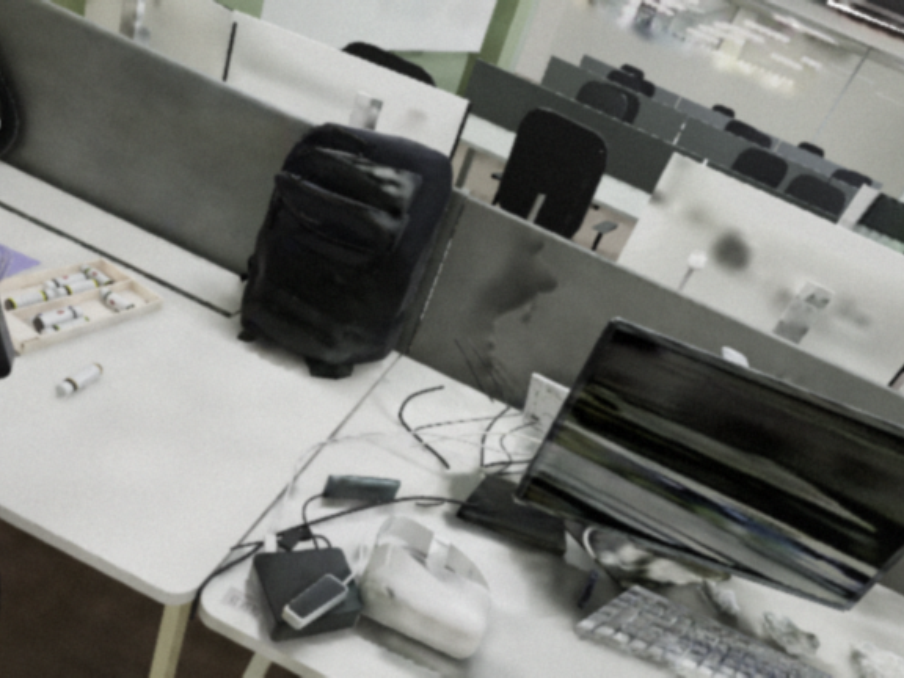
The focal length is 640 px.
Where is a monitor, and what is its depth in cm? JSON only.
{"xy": [823, 477], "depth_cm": 98.8}
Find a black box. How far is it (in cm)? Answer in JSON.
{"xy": [294, 579], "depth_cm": 85.6}
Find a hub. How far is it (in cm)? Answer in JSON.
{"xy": [353, 484], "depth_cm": 103.7}
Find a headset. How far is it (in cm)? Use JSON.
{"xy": [410, 603], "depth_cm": 85.5}
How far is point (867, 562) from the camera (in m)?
1.052
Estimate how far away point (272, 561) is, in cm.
86.8
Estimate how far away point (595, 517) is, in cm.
107.3
